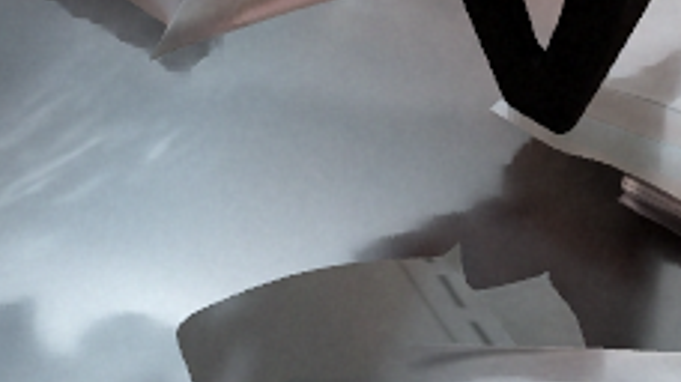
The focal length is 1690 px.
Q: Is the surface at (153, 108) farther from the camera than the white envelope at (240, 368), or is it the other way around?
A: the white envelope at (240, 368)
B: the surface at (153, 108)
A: B
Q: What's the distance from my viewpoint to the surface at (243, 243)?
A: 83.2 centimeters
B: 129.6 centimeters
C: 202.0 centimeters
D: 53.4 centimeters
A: D
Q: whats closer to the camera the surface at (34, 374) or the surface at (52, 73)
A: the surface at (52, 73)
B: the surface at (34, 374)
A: B
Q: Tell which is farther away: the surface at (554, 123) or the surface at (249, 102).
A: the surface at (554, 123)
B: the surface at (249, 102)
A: B
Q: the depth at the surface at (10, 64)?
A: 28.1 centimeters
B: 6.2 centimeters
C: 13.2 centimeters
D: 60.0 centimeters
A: D
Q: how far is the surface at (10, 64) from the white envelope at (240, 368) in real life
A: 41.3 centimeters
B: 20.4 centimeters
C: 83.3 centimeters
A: B
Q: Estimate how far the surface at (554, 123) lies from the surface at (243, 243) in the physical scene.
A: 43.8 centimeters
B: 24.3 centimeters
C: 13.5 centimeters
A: B
